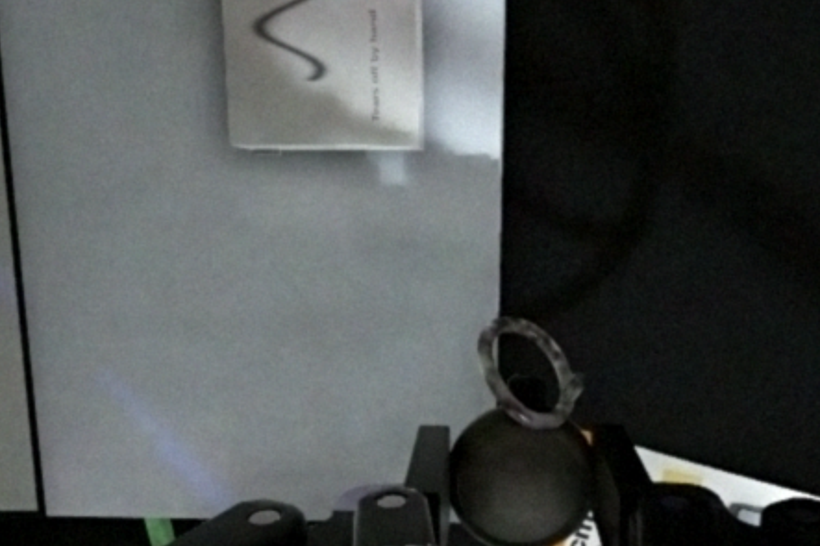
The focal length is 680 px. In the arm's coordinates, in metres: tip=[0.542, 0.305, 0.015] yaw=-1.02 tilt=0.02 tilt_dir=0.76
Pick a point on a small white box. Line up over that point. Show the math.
Small white box: at (293, 10)
Where the gripper would land: (513, 391)
Offset right in the image: about -0.056 m
Offset up in the image: about 0.107 m
Image right, in the arm's axes = (cos(yaw), sin(yaw)) = (cos(-1.02), sin(-1.02)) = (0.523, -0.852)
Image up, in the arm's axes = (-sin(yaw), cos(yaw)) = (0.852, 0.523)
Move = offset right * image right + offset up * image up = -0.056 * (0.523, -0.852) + 0.107 * (0.852, 0.523) = (0.062, 0.104) m
New position = tip + move = (0.542, 0.305) + (0.062, 0.104) = (0.604, 0.409) m
Length of the move = sqrt(0.062^2 + 0.104^2) = 0.121 m
Lined up before moving (within 0.02 m)? 0.121 >= 0.02, so no
